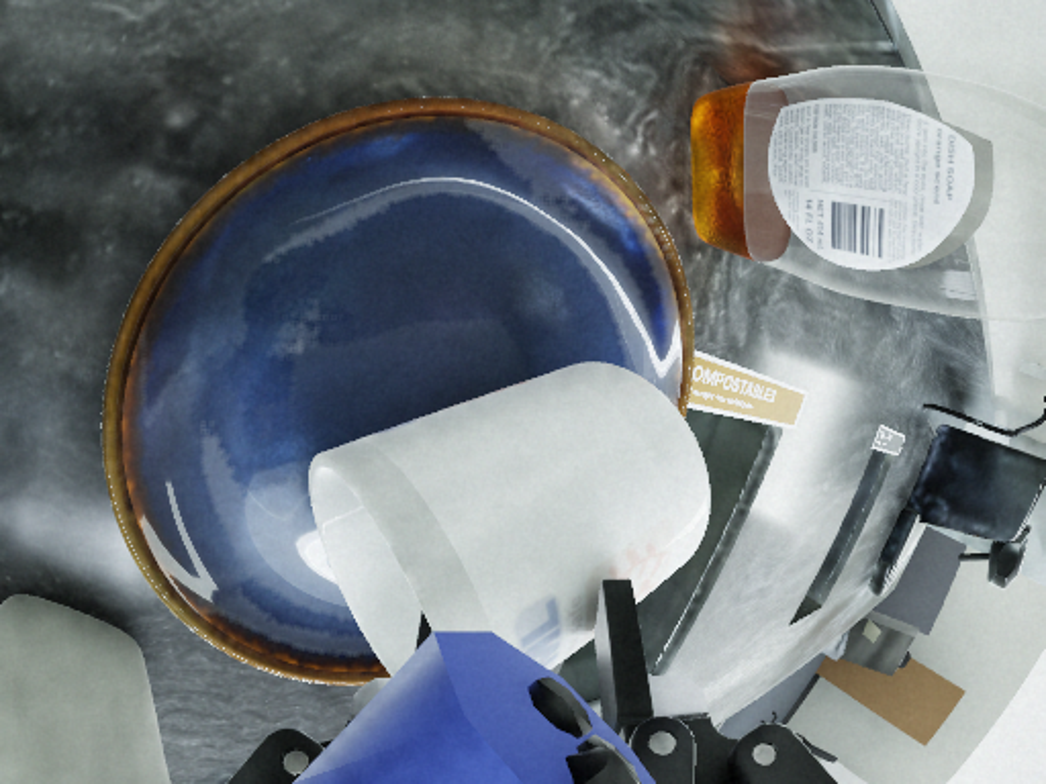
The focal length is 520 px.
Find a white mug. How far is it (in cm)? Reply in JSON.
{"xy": [456, 525], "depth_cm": 10.2}
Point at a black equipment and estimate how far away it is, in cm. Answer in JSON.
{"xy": [1006, 478], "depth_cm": 67.0}
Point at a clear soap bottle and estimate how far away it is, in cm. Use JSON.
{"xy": [963, 241], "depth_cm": 12.3}
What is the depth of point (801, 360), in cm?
34.1
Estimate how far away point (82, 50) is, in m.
0.085
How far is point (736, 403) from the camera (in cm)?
30.4
